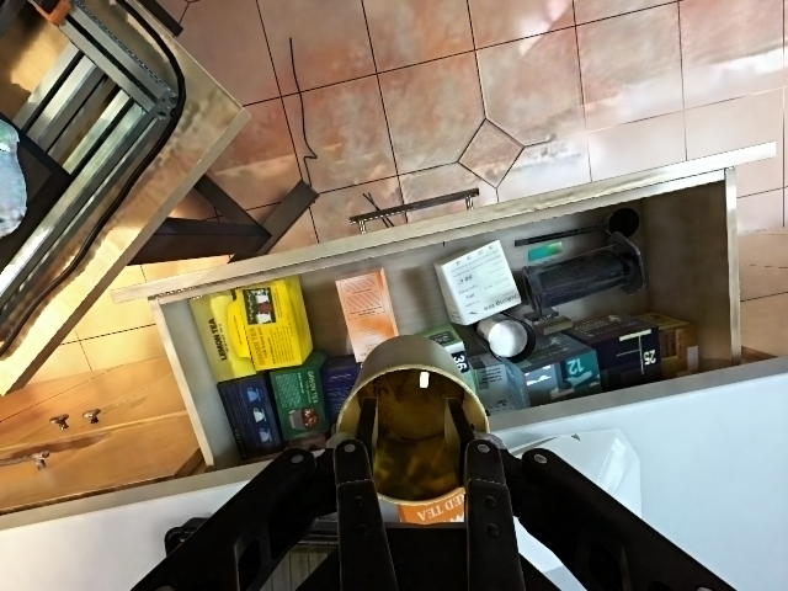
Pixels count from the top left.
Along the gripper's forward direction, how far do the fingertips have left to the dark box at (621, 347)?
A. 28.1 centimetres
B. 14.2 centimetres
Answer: A
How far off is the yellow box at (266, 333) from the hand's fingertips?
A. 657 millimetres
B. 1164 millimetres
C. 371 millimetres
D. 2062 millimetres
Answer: C
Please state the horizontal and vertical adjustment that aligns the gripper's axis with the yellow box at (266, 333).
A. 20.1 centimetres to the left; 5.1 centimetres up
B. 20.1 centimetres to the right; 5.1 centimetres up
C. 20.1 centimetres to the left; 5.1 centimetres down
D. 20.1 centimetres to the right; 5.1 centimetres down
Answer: C
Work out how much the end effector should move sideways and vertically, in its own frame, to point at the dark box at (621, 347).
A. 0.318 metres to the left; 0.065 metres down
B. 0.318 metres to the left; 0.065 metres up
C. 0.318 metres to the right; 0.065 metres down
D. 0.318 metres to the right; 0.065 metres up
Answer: C
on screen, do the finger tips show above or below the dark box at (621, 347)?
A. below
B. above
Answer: A
